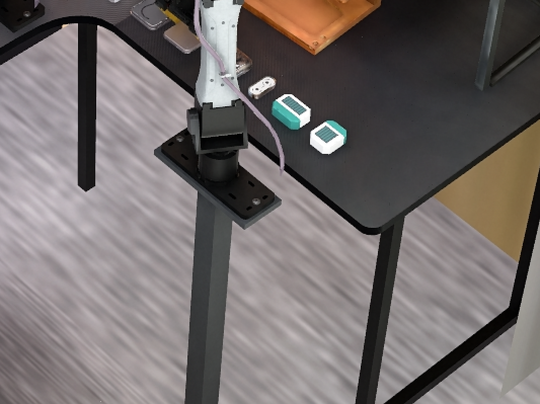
the white teal block seen at (294, 114) - width: 0.06 meters.
the white teal block seen at (294, 114) distance to camera: 3.80 meters.
